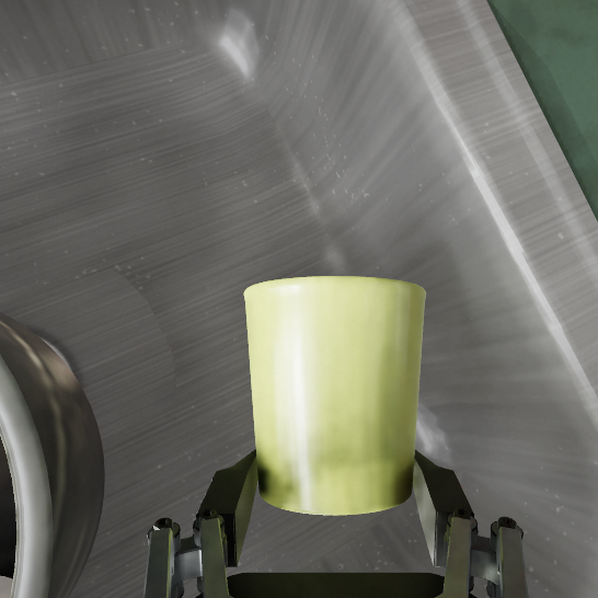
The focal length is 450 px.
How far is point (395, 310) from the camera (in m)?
0.17
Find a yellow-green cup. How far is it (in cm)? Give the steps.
Position in the image: (368, 329)
Edges: (335, 276), (335, 514)
Size in pixels = 514 − 276 = 238 px
Real size ≈ 8.7 cm
Distance = focal length × real size ÷ size in pixels = 450 × 8.7 ÷ 238 = 16.4 cm
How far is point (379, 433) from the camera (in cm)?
16.9
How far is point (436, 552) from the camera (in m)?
0.15
